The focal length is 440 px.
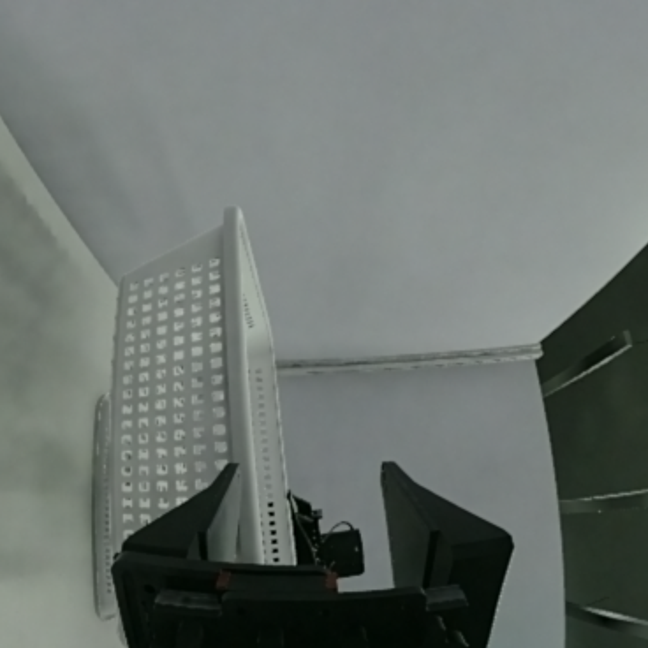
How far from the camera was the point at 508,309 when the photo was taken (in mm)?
835

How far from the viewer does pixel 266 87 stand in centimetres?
34.2

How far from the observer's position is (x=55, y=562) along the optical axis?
15.93 inches

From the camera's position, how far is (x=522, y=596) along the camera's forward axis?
2.751 feet

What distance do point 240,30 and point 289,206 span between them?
0.786 ft

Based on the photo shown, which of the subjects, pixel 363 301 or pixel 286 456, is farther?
pixel 286 456

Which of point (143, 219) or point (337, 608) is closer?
point (337, 608)

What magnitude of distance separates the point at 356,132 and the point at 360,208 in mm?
125

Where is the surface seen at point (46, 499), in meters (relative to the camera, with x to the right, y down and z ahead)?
(-0.316, 0.216, 0.412)

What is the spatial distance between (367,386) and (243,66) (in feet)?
2.732

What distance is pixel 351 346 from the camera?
37.97 inches

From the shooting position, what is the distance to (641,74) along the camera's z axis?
0.314 meters

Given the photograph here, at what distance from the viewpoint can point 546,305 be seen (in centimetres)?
83.6

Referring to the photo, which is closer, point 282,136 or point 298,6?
point 298,6

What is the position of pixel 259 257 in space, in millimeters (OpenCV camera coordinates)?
(-91, -93, 608)

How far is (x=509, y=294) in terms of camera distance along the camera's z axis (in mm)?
774

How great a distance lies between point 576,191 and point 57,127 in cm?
62.6

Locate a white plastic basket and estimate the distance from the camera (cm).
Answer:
(252, 344), 52.5 cm
